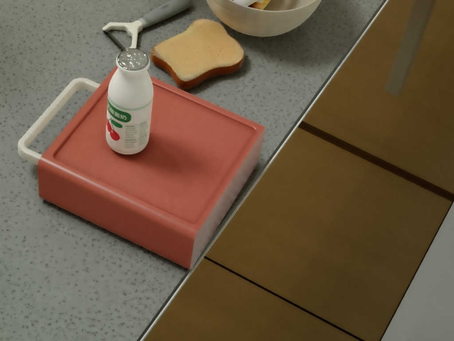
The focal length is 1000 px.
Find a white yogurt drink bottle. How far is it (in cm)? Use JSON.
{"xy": [123, 102], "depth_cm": 112.2}
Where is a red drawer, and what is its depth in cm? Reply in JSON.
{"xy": [183, 152], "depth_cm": 121.2}
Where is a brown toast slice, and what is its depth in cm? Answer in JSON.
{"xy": [200, 40], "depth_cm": 141.1}
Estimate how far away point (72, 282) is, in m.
1.17
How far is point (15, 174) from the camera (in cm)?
125.6
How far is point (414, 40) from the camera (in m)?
2.30
